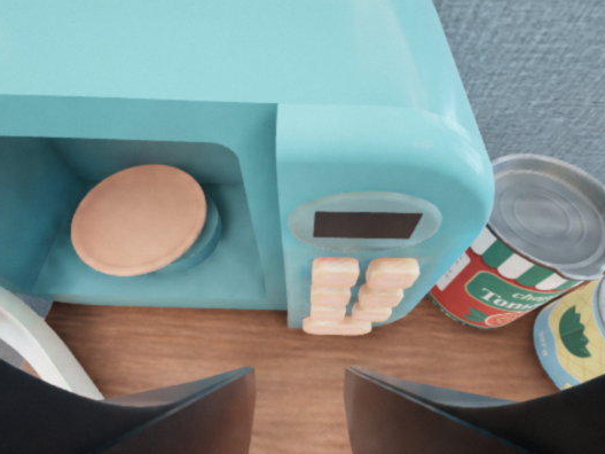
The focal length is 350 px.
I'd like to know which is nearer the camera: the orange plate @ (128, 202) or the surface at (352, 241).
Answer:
the surface at (352, 241)
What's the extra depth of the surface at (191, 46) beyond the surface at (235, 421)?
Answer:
approximately 0.023 m
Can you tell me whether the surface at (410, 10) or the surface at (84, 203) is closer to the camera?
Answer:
the surface at (410, 10)
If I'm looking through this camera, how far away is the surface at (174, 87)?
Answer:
approximately 0.087 m
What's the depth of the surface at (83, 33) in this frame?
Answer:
approximately 0.098 m
